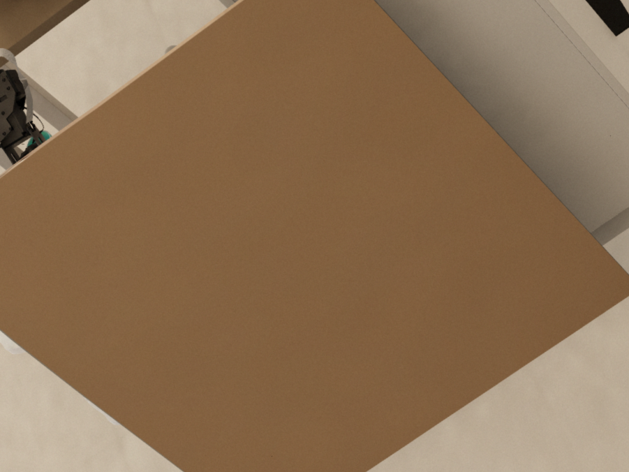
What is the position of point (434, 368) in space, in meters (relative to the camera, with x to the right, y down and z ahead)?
(0.162, 0.179, 3.293)

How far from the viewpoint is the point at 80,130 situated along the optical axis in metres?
2.839

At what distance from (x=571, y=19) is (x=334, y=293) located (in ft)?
1.520

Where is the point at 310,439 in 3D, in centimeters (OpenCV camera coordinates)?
(-0.6, 27.8, 332.2)

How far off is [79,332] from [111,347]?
5.4 cm

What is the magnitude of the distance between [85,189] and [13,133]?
0.423ft

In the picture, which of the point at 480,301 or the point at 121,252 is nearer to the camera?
the point at 121,252

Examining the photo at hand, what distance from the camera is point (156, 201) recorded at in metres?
2.947

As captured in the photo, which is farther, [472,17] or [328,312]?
[328,312]

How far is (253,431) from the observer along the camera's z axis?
3278mm

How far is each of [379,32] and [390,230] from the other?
12.86 inches

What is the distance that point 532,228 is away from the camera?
10.373 feet

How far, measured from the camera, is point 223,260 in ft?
9.995

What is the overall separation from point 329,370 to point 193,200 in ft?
1.283

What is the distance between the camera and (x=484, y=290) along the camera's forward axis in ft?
10.550

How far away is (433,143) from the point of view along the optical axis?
301.0cm

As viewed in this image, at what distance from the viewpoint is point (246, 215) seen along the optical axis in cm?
300.5

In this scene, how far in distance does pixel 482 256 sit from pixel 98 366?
518mm

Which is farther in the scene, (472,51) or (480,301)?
(480,301)

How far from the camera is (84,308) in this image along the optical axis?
303.6 cm

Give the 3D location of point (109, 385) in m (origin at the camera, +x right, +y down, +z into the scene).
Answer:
(-0.264, 0.193, 3.141)
